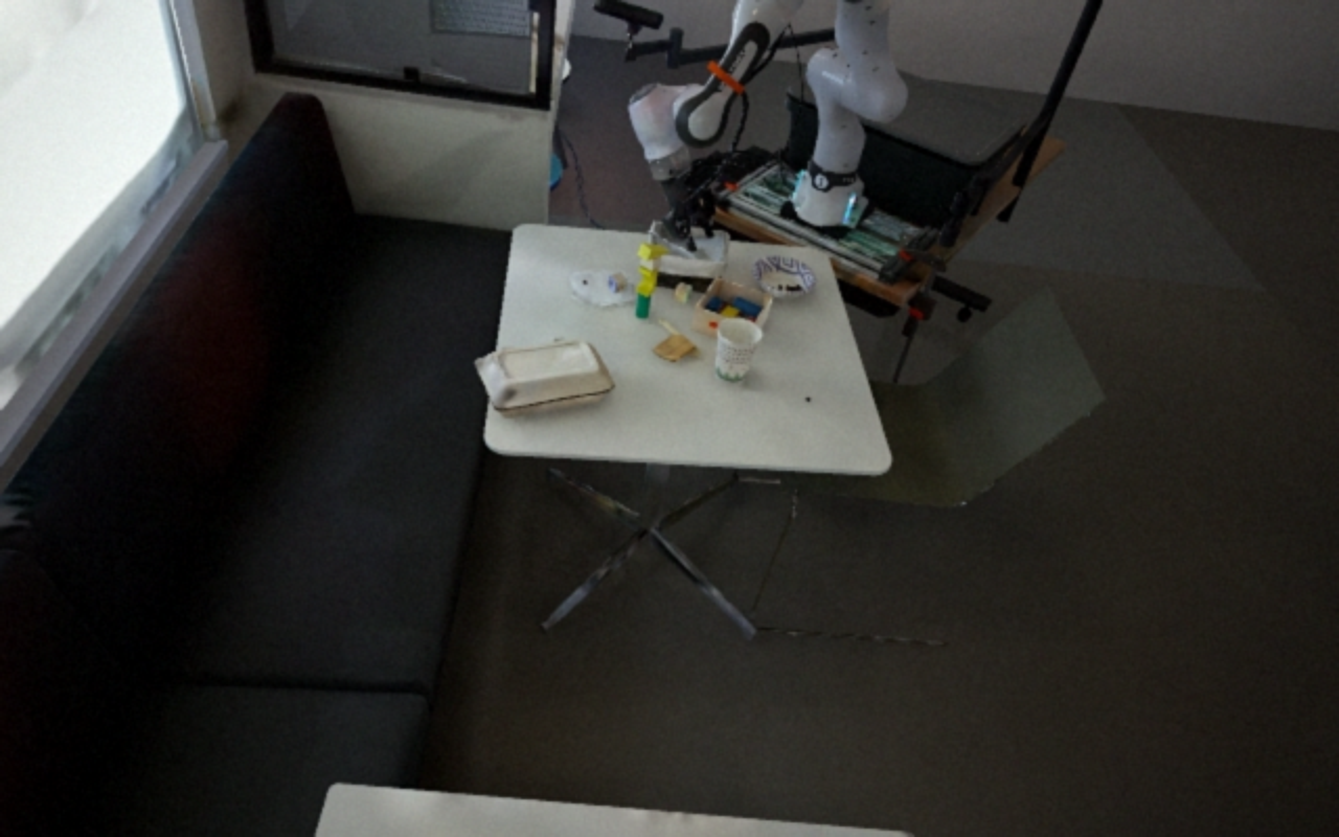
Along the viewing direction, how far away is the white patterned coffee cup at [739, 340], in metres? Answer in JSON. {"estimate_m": 1.85}
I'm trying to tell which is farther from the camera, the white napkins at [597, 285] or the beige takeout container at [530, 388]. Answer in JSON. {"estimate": "white napkins"}
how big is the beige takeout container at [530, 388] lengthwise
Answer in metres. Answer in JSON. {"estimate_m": 0.23}
